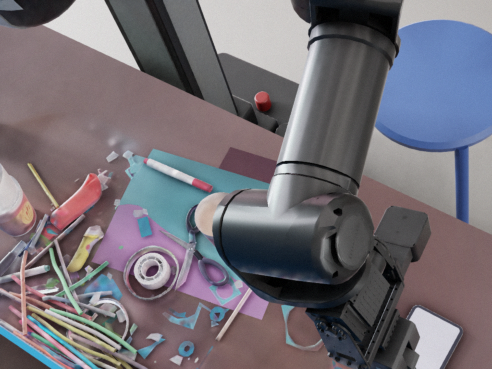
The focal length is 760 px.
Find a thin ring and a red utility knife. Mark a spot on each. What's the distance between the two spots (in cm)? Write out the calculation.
Thin ring: pixel (154, 248), depth ≈ 118.1 cm
Red utility knife: pixel (76, 204), depth ≈ 122.9 cm
Offset across the image ≈ 14.8 cm
Depth offset = 122.9 - 118.1 = 4.8 cm
Distance = sqrt(offset across the image^2 + depth offset^2) = sqrt(14.8^2 + 4.8^2) = 15.6 cm
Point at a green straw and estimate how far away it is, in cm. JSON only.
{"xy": [104, 329], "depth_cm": 112.0}
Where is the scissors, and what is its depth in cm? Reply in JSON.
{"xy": [188, 256], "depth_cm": 116.5}
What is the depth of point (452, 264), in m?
1.087
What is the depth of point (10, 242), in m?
1.245
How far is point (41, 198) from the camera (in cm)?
127.5
